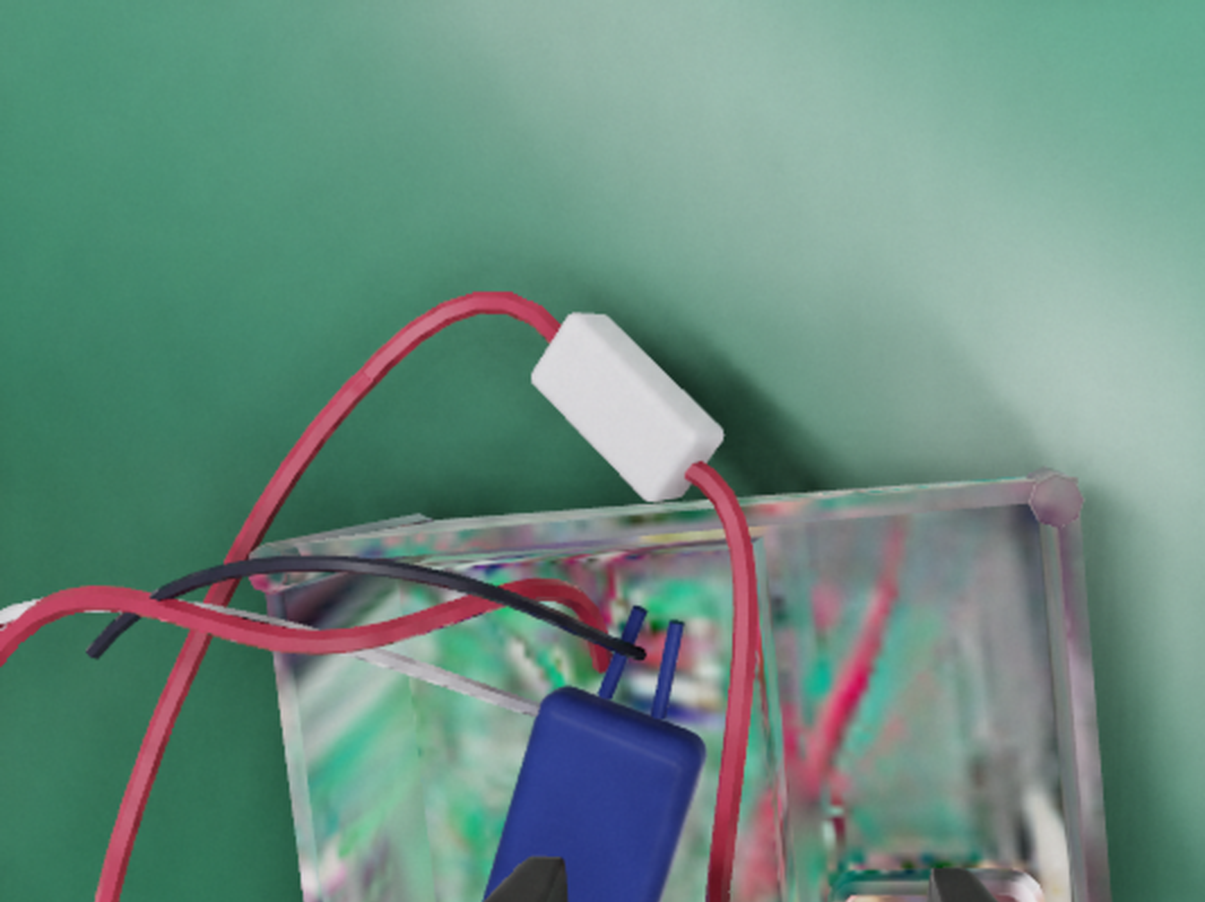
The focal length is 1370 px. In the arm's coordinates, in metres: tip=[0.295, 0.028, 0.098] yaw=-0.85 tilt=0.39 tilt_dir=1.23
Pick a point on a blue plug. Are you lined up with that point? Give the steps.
Blue plug: pixel (613, 783)
Going straight down, the gripper lands at: (830, 753)
Gap right in the image ≈ -0.019 m
Gap up in the image ≈ 0.001 m
Image right, in the arm's axes = (cos(yaw), sin(yaw)) = (cos(-0.85), sin(-0.85)) = (0.660, -0.751)
Image up, in the arm's axes = (-sin(yaw), cos(yaw)) = (0.751, 0.660)
Move = gap right × image right + gap up × image up = -0.019 × (0.660, -0.751) + 0.001 × (0.751, 0.660) = (-0.012, 0.015) m
Goal = tip + move = (0.295, 0.028) + (-0.012, 0.015) = (0.283, 0.043) m
Length of the move = √((-0.012)² + 0.015²) = 0.019 m
Lined up (within 0.02 m)? 0.019 < 0.02, so yes
